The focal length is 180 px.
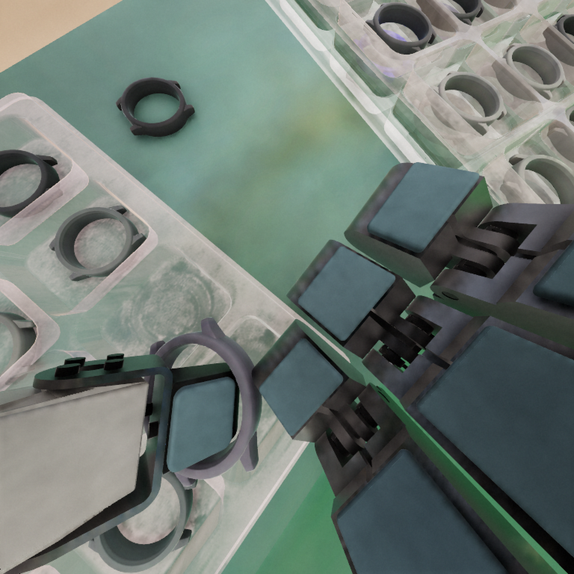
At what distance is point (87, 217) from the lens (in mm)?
130

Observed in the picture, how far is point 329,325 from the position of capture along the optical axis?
0.162 feet

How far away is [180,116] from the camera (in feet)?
0.491

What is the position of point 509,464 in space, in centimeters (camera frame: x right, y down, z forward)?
(3.3, 2.6, 2.7)

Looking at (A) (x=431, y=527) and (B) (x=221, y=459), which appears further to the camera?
(B) (x=221, y=459)

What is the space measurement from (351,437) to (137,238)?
0.550ft

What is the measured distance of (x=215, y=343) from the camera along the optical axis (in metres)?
0.065

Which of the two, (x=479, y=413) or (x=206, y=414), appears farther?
(x=206, y=414)

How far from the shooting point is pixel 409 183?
0.048m

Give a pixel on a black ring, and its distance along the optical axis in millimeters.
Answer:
[148, 86], 154 millimeters

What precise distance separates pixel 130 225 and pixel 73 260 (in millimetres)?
46

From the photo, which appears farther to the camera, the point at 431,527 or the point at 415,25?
the point at 415,25

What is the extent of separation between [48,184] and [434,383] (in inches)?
9.61

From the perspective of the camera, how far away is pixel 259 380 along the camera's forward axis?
0.059 metres

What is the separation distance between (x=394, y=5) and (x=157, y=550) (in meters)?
0.425

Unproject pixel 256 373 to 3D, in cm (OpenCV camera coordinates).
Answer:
(-1.0, 2.9, 6.1)

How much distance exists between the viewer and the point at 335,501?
44 mm

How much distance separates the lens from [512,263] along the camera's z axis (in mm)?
41
